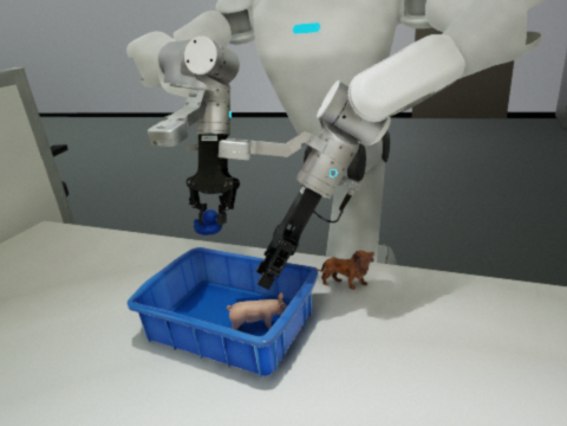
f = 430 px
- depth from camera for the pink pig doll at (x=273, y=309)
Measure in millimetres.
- 637 millimeters
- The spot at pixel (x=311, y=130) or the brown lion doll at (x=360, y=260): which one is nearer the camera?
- the brown lion doll at (x=360, y=260)
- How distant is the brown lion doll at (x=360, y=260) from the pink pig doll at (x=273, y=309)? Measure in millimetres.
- 166 millimeters
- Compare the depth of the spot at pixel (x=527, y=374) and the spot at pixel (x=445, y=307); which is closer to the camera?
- the spot at pixel (x=527, y=374)
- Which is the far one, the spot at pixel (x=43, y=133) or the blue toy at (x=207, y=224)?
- the spot at pixel (x=43, y=133)
